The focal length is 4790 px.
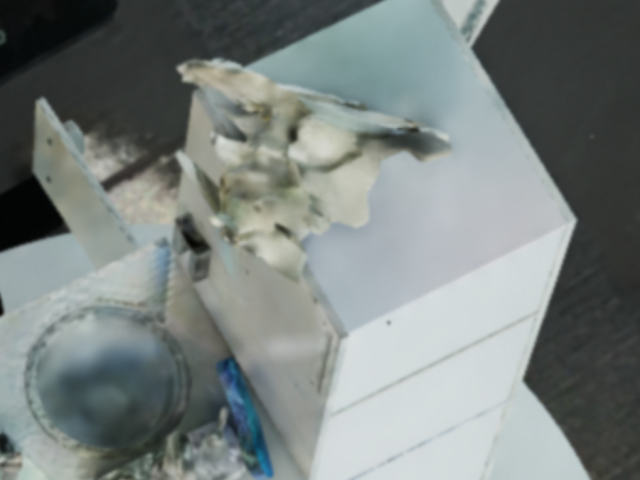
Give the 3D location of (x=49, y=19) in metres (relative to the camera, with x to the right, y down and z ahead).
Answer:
(-0.301, -0.246, 5.344)

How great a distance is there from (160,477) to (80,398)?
16.3 cm

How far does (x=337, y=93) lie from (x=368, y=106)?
31mm

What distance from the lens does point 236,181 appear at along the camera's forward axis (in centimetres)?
443.6

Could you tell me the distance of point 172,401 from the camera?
15.761ft

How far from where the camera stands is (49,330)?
4796mm

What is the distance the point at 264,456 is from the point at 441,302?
313mm

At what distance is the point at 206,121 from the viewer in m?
4.50

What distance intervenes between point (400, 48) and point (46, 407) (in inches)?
22.06

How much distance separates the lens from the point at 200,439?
15.581 ft

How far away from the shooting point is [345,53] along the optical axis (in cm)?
452.7

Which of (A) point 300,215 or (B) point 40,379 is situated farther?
(B) point 40,379

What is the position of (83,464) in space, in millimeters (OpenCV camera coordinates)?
(-234, 222, 4746)

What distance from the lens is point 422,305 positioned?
14.672ft

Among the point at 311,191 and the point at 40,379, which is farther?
the point at 40,379

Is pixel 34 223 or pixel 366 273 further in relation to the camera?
pixel 34 223

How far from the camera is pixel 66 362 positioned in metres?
4.83
